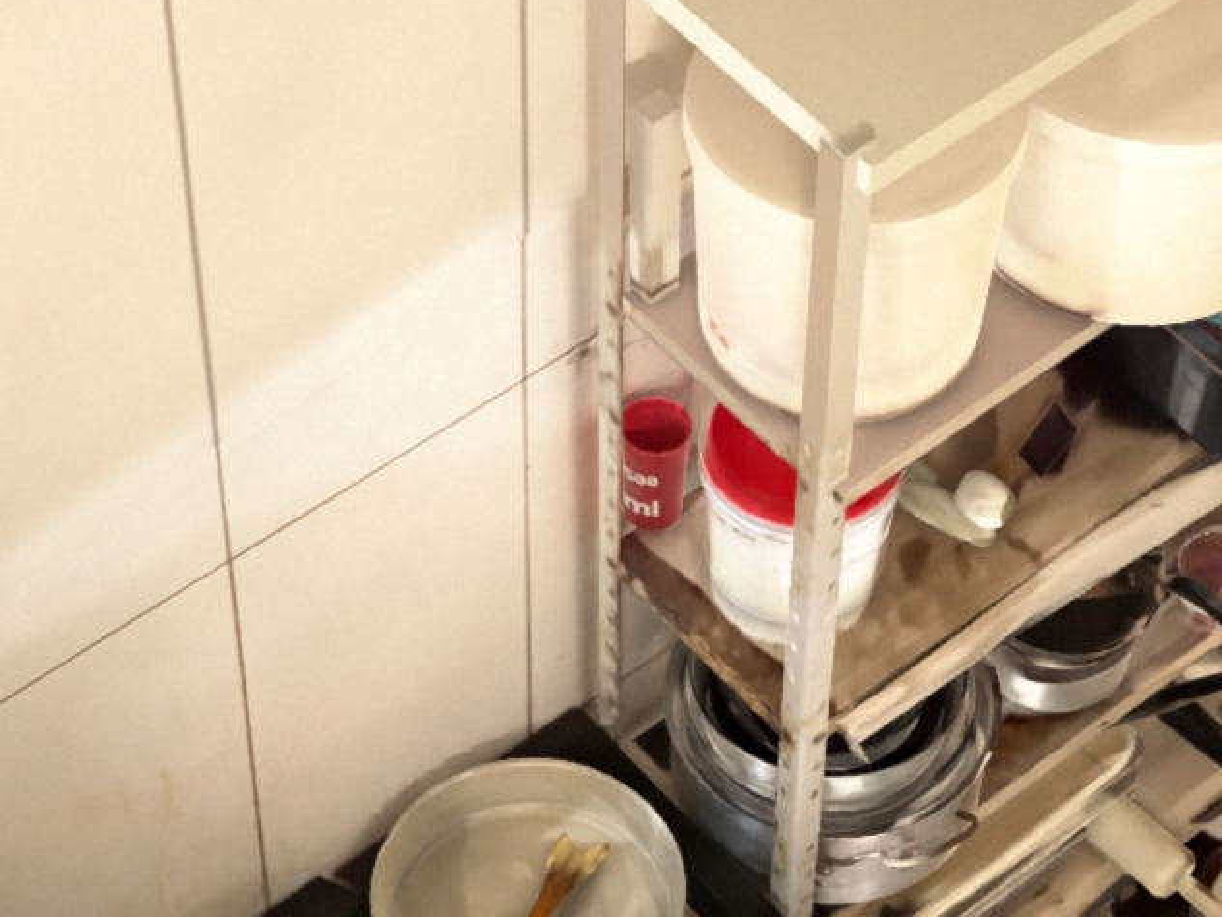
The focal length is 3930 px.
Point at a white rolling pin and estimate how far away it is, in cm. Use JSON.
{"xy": [1157, 846], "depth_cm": 428.0}
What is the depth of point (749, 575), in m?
3.645
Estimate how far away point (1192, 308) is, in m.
3.424
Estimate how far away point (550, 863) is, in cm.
384.4
